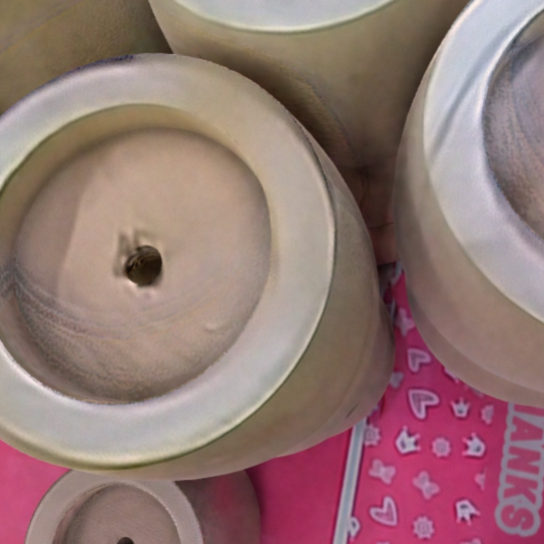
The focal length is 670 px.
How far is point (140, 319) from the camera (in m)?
0.20
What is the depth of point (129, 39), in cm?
28.6
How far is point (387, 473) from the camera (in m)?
0.53
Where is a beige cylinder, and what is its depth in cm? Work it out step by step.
Location: (92, 265)
Opposite edges: (151, 53), (151, 480)
Size in pixels = 480 - 53 = 427 px
Actual size ≈ 12.2 cm
Distance = focal length * actual size / size in pixels = 670 * 12.2 / 427 = 19.1 cm
